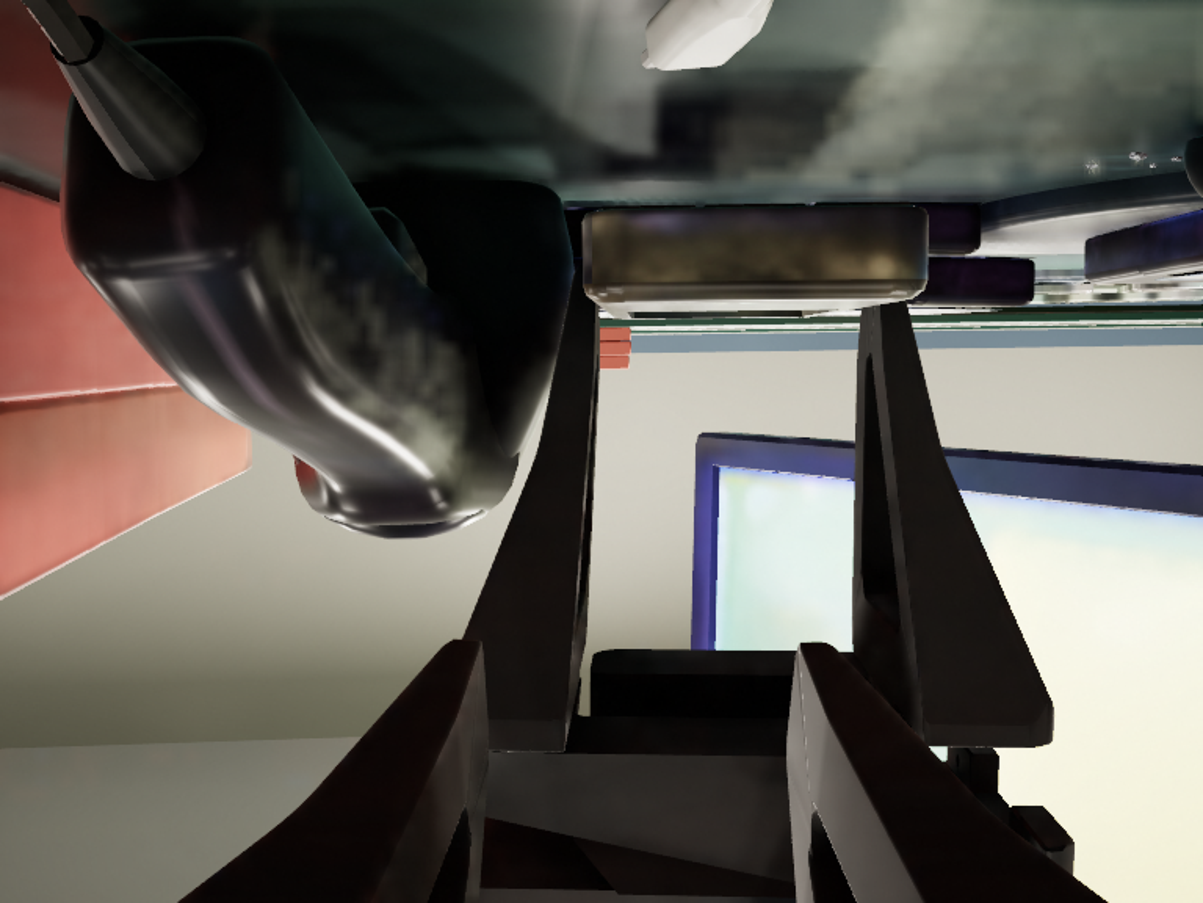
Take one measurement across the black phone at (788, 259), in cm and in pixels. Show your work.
Physical span ~ 4.6 cm
Opposite edges: (582, 262), (927, 258)
Apparent span = sqrt((927 - 582)**2 + (262 - 258)**2) = 345 px
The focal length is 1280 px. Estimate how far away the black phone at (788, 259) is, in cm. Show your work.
Distance = focal length * physical span / apparent span = 1280 * 4.6 / 345 = 17.1 cm
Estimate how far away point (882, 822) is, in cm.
8.0
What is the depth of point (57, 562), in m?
0.270
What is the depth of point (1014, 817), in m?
0.206
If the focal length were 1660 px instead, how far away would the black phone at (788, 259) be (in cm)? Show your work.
Distance = focal length * physical span / apparent span = 1660 * 4.6 / 345 = 22.1 cm
